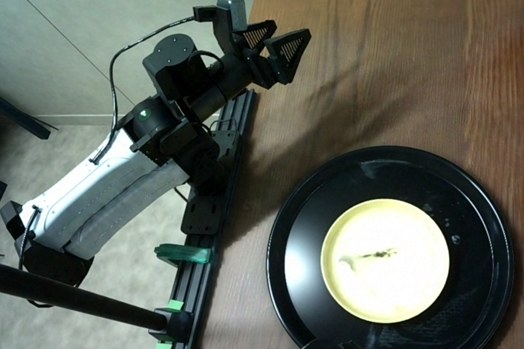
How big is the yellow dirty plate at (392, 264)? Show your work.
True size ≈ 18.6 cm
Edges: (321, 261), (449, 261)
Size in the image = 449 - 321 = 128 px
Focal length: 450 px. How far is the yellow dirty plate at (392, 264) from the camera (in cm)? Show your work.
Depth = focal length · true size / size in the image = 450 · 18.6 / 128 = 65.4 cm
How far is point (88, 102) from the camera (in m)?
1.85
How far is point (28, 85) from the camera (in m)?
1.80
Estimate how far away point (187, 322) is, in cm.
70.1
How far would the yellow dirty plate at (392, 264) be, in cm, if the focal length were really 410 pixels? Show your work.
Depth = focal length · true size / size in the image = 410 · 18.6 / 128 = 59.6 cm
